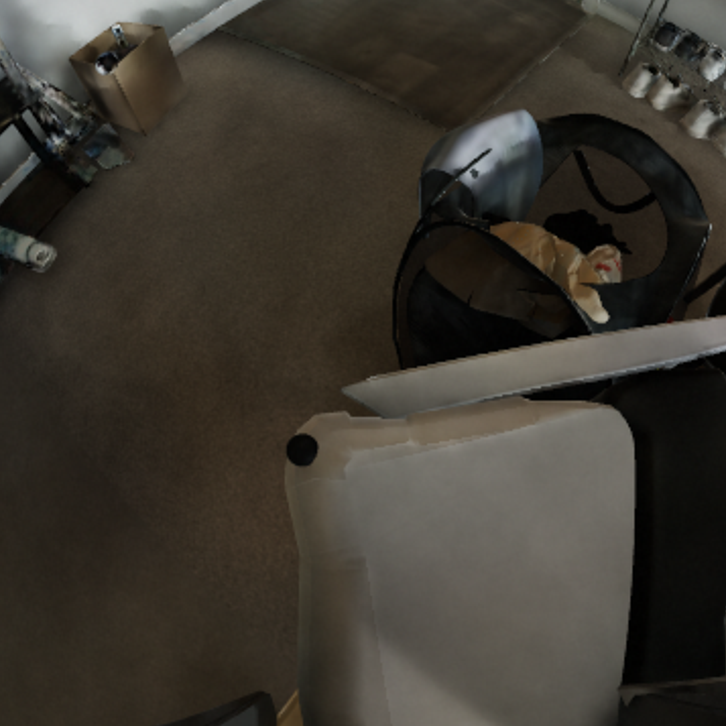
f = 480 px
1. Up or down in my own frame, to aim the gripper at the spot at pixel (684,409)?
up
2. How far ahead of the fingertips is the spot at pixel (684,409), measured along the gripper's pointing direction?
2.9 cm
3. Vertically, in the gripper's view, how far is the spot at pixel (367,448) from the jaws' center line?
up: 5.8 cm
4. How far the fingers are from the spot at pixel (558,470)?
6.0 cm
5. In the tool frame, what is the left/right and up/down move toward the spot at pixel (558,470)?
right: 2.2 cm and up: 5.4 cm
